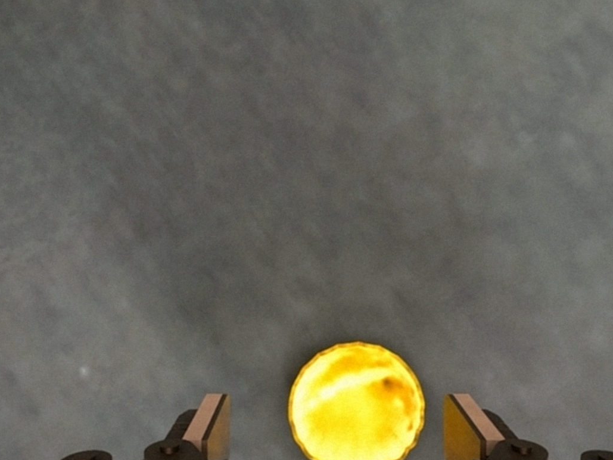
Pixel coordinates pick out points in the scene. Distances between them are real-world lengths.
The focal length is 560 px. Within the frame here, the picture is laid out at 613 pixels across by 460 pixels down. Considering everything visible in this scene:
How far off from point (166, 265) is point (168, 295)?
1.2 cm

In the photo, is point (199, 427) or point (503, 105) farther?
point (503, 105)

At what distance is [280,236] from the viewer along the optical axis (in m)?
0.22

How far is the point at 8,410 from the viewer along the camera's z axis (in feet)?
0.73

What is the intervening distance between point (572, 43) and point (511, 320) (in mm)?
110

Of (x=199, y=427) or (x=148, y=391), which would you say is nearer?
(x=199, y=427)

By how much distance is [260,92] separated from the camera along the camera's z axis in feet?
0.71

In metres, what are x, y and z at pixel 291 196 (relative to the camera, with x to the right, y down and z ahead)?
(-0.006, -0.013, 0.219)

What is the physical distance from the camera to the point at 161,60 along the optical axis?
0.22 meters

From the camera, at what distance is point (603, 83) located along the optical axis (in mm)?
215

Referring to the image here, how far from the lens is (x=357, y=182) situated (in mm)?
218

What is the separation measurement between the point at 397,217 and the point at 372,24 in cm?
7.5

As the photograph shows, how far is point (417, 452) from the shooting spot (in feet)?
0.73

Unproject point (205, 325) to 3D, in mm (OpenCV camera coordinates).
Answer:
(-40, 38, 221)

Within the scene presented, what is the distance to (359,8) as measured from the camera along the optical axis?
216mm

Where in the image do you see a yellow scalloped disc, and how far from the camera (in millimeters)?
(380, 427), 216 millimeters

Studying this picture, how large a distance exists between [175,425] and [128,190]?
0.318ft
